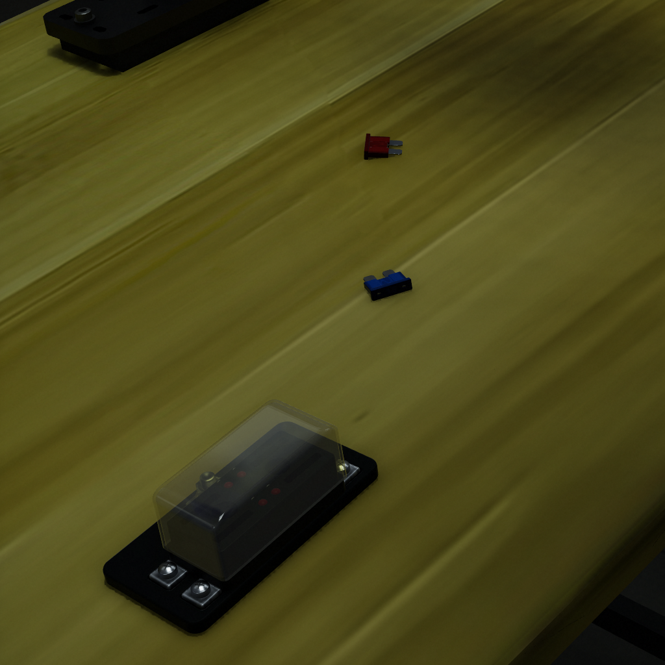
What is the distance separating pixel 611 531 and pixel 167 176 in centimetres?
35.0

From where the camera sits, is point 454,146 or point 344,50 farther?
point 344,50

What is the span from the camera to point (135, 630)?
514mm

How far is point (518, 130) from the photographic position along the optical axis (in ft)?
2.54

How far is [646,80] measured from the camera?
802 millimetres

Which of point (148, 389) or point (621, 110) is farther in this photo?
point (621, 110)

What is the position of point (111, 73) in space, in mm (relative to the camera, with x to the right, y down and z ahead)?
(-133, -156, 894)

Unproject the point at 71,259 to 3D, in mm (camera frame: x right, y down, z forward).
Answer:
(-127, -36, 723)

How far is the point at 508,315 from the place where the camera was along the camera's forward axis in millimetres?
640

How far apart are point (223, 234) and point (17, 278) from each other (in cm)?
10.2

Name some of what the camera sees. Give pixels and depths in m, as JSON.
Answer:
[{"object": "clear box", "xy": [306, 448], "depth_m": 0.525}, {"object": "red fuse", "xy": [372, 146], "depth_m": 0.771}, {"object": "blue fuse", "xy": [382, 287], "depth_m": 0.659}]

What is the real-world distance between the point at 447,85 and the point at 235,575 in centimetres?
39.5

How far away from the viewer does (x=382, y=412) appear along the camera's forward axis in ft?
1.96

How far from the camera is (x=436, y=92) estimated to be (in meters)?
0.82

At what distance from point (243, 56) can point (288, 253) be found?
9.04 inches

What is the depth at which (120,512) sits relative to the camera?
1.856ft

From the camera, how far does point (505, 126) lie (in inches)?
30.65

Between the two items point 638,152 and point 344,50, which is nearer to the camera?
point 638,152
